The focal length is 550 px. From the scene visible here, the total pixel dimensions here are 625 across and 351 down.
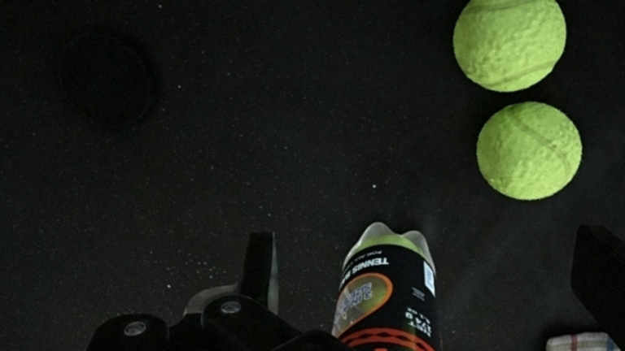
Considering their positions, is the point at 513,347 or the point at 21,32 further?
the point at 513,347

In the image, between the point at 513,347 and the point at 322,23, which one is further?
the point at 513,347

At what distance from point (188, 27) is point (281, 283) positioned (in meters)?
0.242

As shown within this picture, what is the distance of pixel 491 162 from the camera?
37.4 cm

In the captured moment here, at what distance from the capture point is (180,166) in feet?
1.562

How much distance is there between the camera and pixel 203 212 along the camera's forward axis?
493 mm

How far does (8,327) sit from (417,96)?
0.499m

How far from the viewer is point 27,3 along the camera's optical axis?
1.421 feet

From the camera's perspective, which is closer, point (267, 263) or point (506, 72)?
point (267, 263)

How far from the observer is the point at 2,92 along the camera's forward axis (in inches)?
18.56

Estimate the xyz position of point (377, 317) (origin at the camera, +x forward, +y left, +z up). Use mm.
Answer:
(350, -41, -90)

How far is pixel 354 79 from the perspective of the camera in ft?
1.375

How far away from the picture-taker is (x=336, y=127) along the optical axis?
43.9cm

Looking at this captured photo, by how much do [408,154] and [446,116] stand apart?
0.042 meters

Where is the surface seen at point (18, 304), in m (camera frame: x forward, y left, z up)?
(0.580, 0.309, -0.135)

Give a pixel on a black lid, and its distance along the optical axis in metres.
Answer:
[121, 69], 0.436 metres

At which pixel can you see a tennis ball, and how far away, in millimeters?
(537, 153), 355 millimeters

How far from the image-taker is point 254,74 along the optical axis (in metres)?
0.430

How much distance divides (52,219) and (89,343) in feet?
1.534
